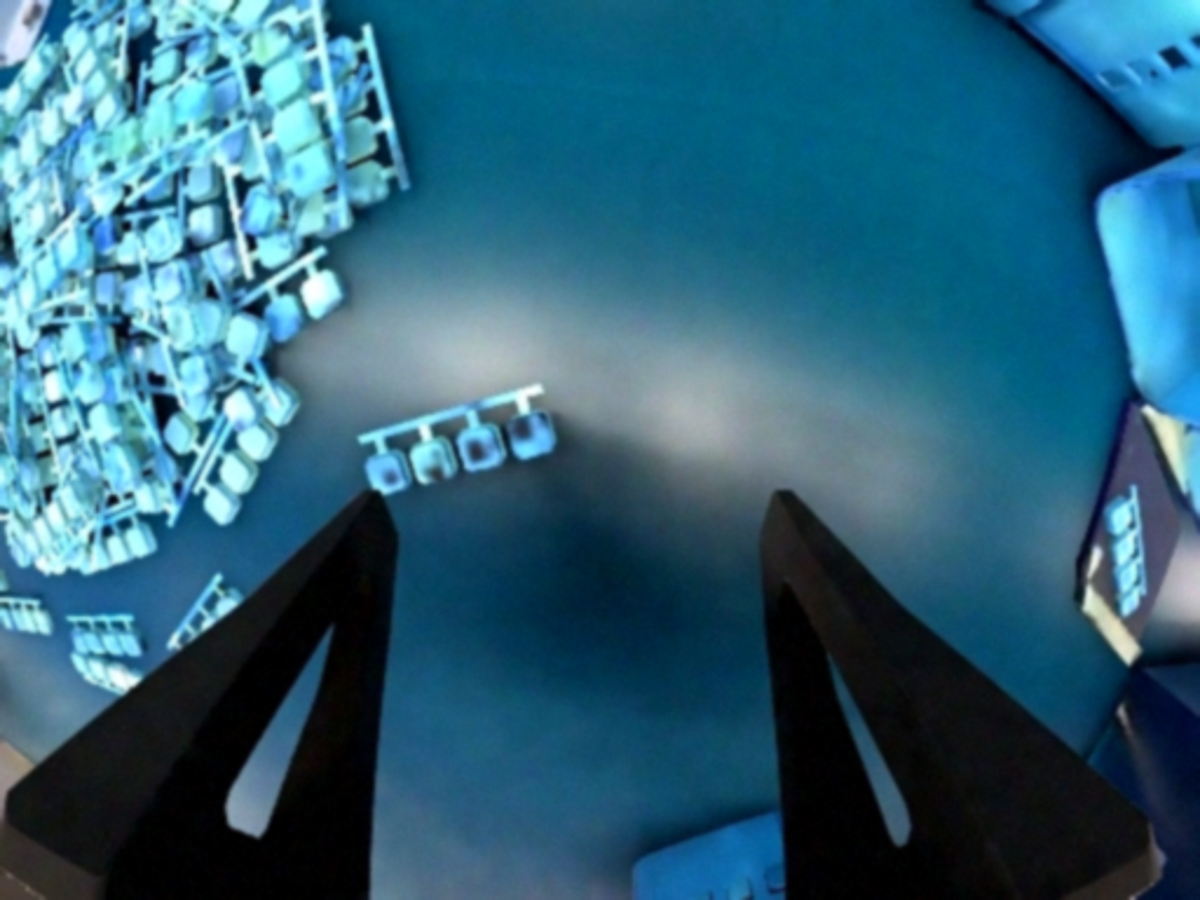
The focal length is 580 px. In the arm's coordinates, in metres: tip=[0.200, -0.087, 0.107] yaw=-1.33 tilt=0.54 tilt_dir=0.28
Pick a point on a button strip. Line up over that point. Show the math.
Button strip: at (441, 465)
Spot straight below the gripper: (587, 450)
Error right in the image ≈ -0.036 m
Error up in the image ≈ -0.004 m
Image right, in the arm's axes = (cos(yaw), sin(yaw)) = (cos(-1.33), sin(-1.33)) = (0.238, -0.971)
Image up, in the arm's axes = (-sin(yaw), cos(yaw)) = (0.971, 0.238)
Move = error right · image right + error up · image up = -0.036 · (0.238, -0.971) + (-0.004) · (0.971, 0.238) = (-0.012, 0.034) m
New position = tip + move = (0.200, -0.087) + (-0.012, 0.034) = (0.188, -0.053) m
Length of the move = √((-0.012)² + 0.034²) = 0.036 m
Already lined up (within 0.02 m)? 0.036 ≥ 0.02, so no
